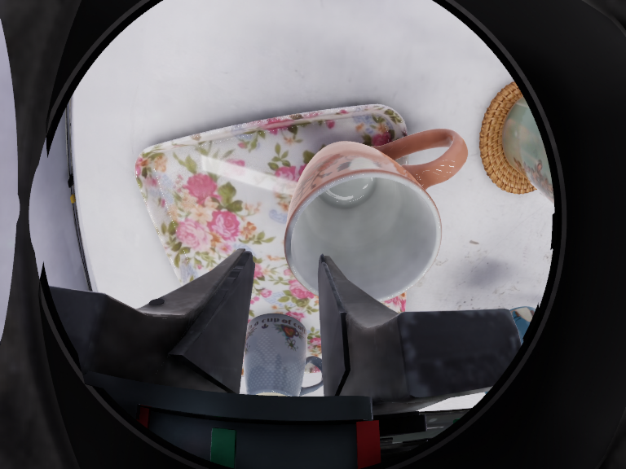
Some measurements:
### Judging from the image, how far is the woven coaster at pixel (492, 164) from the orange cup at pixel (390, 233)? I need it in cm. Answer in a sentence.
It's about 12.1cm.

### Pixel (251, 208) is it farther from camera than pixel (221, 344)?
yes

### Estimate the distance from the camera to the woven coaster at pixel (492, 164). I need it in cm. Tell me briefly.
Looks like 23.9cm.

### what's the gap in depth from the orange cup at pixel (390, 233) to pixel (254, 201)
I need it in cm. Answer in a sentence.
My estimate is 4.7cm.

### how far is it pixel (254, 201) to pixel (251, 208)
I need it in cm. Answer in a sentence.
That's roughly 0.7cm.

